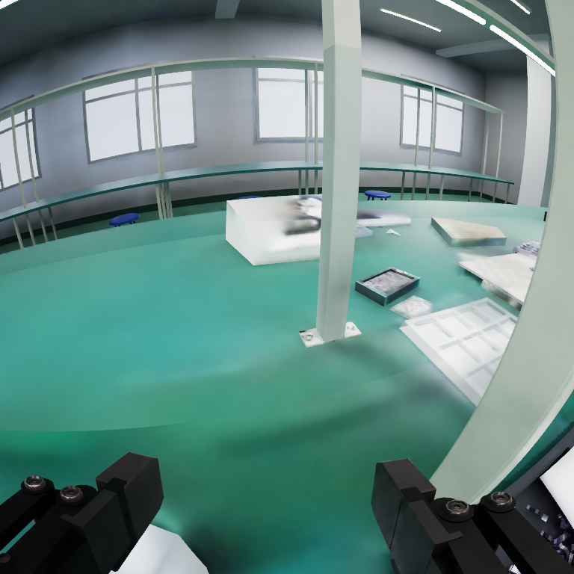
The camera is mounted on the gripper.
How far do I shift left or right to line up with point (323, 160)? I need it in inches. Right: 2.0 inches
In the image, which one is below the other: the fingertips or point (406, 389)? The fingertips
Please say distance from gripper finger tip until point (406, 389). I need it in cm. Approx. 32.8 centimetres
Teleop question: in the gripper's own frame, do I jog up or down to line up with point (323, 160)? Up
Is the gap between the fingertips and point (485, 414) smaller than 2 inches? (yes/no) No
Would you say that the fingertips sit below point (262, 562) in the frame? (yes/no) No
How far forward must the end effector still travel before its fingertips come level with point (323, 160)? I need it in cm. Approx. 25.0 centimetres
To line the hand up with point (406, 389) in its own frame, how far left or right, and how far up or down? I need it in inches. Right: 6.3 inches; down: 2.0 inches
